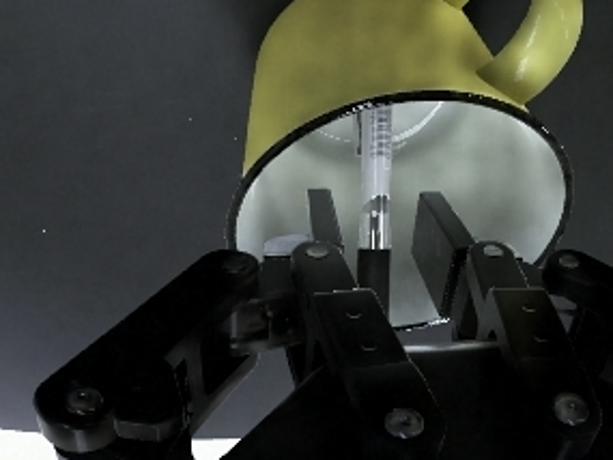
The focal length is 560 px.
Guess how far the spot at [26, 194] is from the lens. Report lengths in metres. The distance between the lens and the spot at [26, 194] is 0.254 m.
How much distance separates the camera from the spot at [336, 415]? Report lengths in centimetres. The spot at [336, 415] has a depth from the camera of 8.3 cm.
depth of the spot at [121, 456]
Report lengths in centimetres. The spot at [121, 456] lies at roughly 7.8 cm from the camera.
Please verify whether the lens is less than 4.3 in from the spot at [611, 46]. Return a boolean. false
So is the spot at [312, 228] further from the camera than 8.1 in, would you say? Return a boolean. false
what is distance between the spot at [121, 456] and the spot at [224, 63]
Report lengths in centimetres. The distance from the spot at [121, 456] to the spot at [224, 63] is 16.0 cm.
